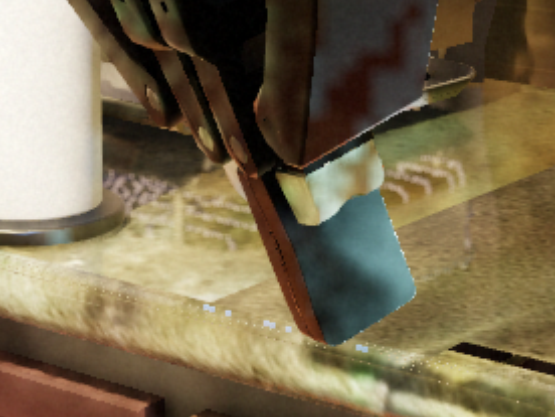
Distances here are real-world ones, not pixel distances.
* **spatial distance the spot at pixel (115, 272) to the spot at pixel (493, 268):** 21.5 centimeters.
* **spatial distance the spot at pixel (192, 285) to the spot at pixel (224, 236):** 9.7 centimeters.
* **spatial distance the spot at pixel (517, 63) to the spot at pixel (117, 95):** 34.9 centimeters.
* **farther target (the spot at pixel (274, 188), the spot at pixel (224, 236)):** The spot at pixel (224, 236).
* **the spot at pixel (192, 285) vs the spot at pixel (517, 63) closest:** The spot at pixel (192, 285).
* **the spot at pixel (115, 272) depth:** 108.2 centimeters.
